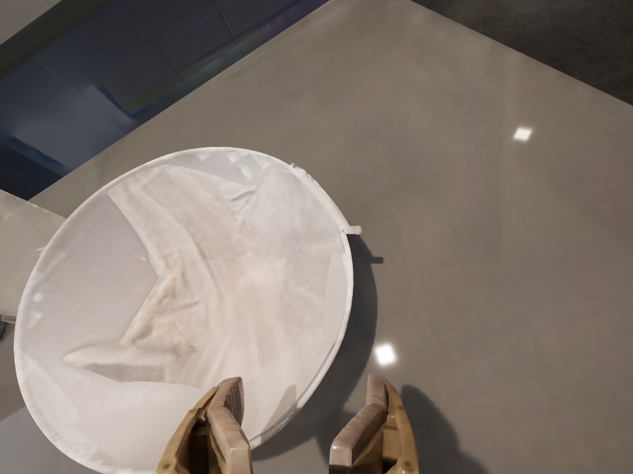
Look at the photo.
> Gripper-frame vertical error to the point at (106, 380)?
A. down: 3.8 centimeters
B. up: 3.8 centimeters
A
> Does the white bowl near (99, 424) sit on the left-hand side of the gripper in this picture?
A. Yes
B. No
A
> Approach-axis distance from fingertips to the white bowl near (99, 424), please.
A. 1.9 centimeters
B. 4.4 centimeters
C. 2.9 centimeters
B
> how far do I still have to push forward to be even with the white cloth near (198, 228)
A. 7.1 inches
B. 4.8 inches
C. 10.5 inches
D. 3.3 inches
A
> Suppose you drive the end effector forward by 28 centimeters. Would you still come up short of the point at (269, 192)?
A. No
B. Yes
A
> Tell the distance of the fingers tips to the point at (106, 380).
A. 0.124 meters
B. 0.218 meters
B
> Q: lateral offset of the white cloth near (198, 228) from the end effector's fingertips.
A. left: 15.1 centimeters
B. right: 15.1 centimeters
A
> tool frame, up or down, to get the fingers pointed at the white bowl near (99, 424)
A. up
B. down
B
